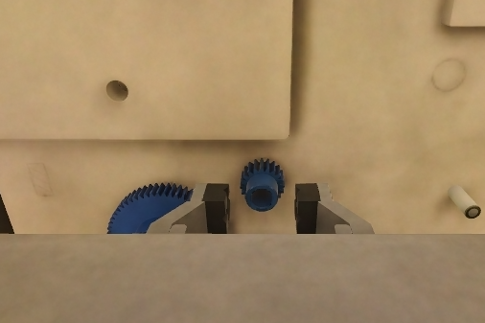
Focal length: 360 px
How wide should I open the fingers to get around the small blue gear @ (269, 188)? No need to be exact.
~2cm.
